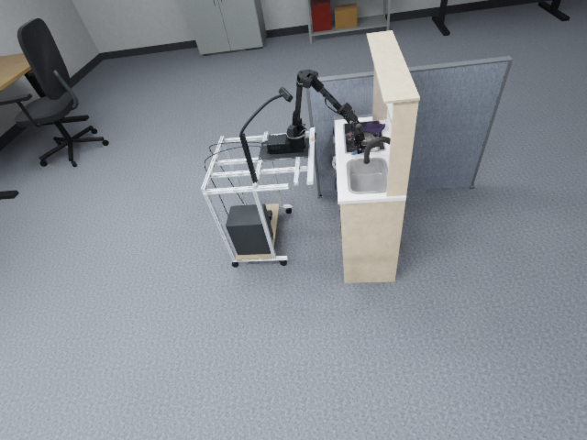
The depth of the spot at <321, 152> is 2.14 metres.
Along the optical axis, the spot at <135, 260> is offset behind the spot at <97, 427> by 0.69 metres.
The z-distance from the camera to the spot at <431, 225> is 2.08 metres.
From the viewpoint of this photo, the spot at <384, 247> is 1.65 metres away.
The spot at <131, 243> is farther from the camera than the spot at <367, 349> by 0.73 metres.
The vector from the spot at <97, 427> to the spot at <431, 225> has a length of 2.04 metres.
